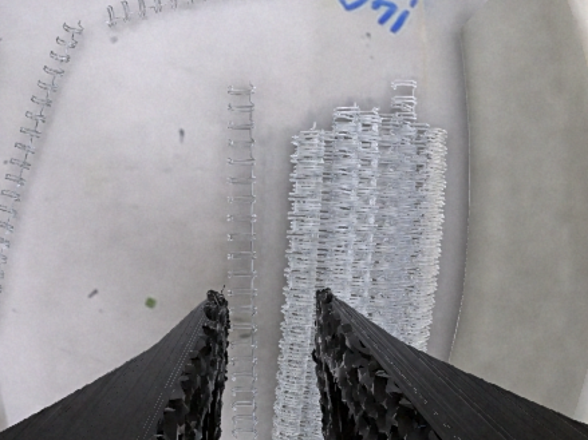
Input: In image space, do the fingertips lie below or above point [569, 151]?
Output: Below
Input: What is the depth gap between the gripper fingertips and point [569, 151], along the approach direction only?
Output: Approximately 2.1 cm
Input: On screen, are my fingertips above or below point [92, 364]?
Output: Above
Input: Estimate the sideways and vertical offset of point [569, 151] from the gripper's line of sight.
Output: Right by 10.6 cm; up by 4.2 cm
